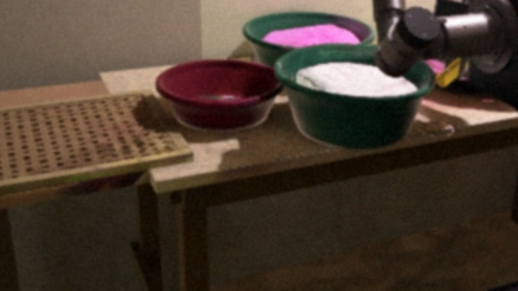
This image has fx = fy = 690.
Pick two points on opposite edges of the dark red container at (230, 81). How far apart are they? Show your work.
Real size ≈ 27.7 cm
Edge pixels: (159, 94), (279, 94)
Size in pixels = 279 - 159 = 120 px
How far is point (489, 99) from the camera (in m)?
1.850
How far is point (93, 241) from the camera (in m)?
2.132
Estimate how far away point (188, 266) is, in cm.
156.3
